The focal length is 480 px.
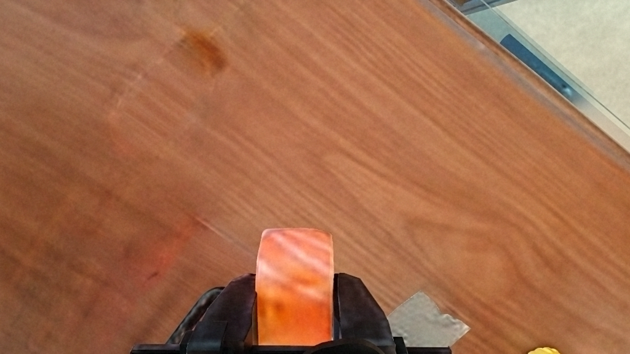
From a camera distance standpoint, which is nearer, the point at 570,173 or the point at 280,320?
the point at 280,320

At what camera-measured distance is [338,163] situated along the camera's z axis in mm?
298

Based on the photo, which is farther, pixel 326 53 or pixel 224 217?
pixel 224 217

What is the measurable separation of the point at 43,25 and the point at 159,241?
0.477 feet

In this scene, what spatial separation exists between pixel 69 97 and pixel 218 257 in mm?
134

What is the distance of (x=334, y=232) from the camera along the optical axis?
1.013 ft

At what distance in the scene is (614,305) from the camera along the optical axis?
0.320m

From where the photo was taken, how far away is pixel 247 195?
11.94 inches

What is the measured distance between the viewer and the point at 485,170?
0.979ft

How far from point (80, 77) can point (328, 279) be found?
8.18 inches

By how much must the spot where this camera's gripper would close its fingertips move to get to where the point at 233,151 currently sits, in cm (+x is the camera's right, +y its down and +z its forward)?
(-4.3, -6.5, 10.7)

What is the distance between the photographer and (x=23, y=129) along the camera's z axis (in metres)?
0.294

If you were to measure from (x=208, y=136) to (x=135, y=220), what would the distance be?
2.92 inches

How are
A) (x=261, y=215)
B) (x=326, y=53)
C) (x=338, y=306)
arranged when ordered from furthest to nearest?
(x=261, y=215)
(x=326, y=53)
(x=338, y=306)

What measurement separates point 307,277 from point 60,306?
0.231 m

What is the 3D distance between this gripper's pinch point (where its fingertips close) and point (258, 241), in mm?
125

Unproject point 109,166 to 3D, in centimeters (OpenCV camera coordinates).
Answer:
(-12.8, -0.6, 29.9)

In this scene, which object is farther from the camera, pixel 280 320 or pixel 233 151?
pixel 233 151

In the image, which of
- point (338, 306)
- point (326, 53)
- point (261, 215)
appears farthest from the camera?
point (261, 215)

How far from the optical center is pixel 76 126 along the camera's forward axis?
29.3cm

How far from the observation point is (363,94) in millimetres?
288

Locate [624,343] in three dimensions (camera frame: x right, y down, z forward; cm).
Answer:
(21.1, 11.4, 32.7)

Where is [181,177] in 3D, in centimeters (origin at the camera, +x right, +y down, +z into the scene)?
(-8.3, 0.0, 30.0)

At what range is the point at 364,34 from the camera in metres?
0.279

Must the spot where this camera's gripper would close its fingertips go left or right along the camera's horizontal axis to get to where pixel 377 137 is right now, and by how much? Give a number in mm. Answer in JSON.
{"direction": "right", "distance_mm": 45}

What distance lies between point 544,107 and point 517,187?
51mm

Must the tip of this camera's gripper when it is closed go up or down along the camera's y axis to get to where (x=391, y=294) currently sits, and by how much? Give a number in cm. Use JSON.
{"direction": "down", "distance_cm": 2.9}
